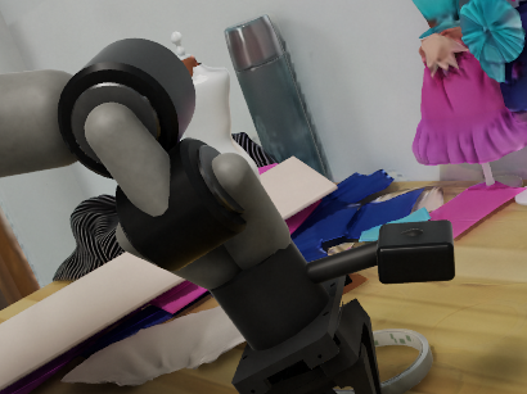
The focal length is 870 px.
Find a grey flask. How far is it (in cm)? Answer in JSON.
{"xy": [274, 91], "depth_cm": 107.3}
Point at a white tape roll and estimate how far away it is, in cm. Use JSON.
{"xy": [406, 380], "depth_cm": 60.4}
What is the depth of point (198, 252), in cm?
46.3
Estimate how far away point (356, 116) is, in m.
1.062
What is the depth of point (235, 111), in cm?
124.3
